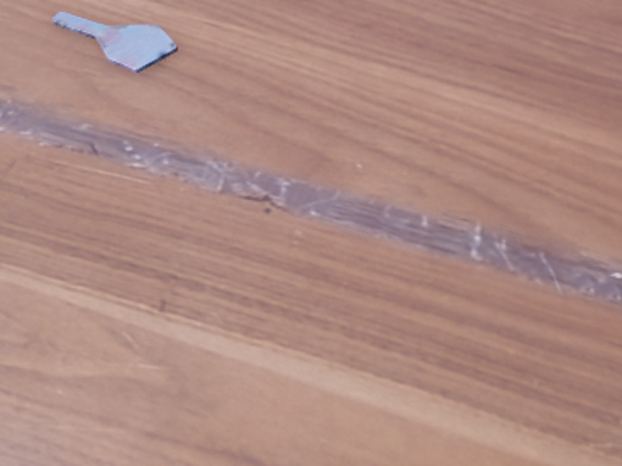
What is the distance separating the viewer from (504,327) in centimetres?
33.6

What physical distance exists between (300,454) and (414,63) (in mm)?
215

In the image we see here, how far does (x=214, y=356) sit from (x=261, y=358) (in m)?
0.02

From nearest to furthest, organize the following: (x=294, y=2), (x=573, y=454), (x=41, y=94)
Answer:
(x=573, y=454)
(x=41, y=94)
(x=294, y=2)

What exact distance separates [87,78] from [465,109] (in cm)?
18.9

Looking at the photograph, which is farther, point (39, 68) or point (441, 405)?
point (39, 68)

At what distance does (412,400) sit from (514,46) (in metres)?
0.21

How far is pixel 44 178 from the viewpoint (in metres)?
0.39

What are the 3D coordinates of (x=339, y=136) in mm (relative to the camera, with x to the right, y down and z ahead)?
(14, -46, 397)

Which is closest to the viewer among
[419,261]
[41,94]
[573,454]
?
[573,454]

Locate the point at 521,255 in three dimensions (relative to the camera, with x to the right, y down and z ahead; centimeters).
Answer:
(9.2, 1.0, 35.6)

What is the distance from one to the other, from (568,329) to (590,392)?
29mm

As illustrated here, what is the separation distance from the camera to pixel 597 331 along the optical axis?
13.13 inches

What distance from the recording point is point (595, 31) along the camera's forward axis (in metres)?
0.44

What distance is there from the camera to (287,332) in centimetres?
33.7

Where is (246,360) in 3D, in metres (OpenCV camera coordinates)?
(-0.025, 0.051, 0.331)

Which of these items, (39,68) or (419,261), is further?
(39,68)

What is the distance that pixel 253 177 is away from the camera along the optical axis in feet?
1.26

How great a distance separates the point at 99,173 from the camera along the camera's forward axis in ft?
1.27

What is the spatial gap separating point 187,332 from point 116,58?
6.38 inches

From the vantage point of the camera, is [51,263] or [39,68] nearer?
[51,263]

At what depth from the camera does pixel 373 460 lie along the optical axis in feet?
1.00

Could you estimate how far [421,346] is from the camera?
332 mm
